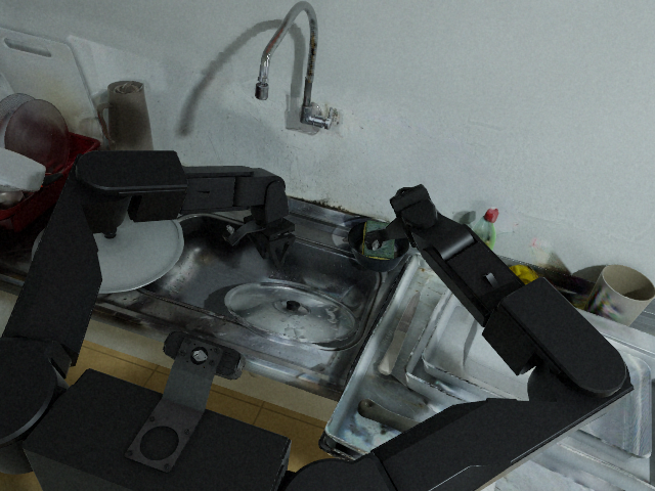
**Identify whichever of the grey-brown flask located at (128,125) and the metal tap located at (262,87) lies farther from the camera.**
the grey-brown flask

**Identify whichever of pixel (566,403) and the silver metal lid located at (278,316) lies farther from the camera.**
the silver metal lid located at (278,316)

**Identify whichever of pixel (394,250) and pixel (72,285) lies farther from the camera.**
pixel (394,250)

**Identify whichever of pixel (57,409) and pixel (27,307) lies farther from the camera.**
pixel (27,307)

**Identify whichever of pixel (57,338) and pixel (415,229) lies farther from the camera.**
pixel (415,229)

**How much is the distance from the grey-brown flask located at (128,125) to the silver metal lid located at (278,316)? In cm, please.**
about 57 centimetres

